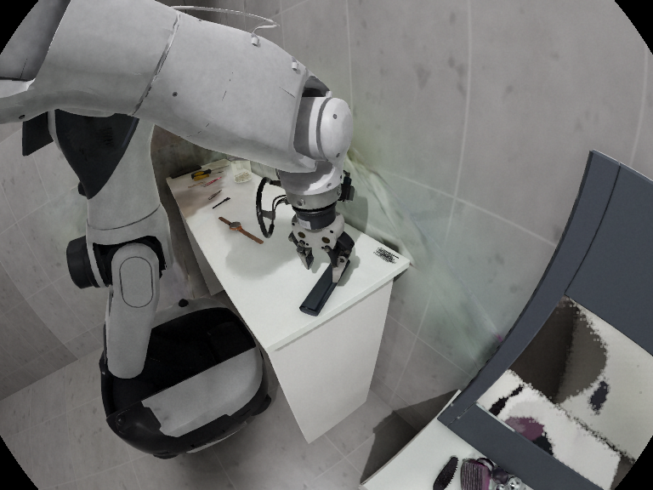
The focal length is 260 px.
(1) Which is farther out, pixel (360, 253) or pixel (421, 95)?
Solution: pixel (360, 253)
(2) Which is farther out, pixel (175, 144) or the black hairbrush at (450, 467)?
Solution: pixel (175, 144)
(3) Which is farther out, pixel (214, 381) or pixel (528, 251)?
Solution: pixel (214, 381)
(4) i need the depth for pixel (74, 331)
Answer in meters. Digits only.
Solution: 1.005
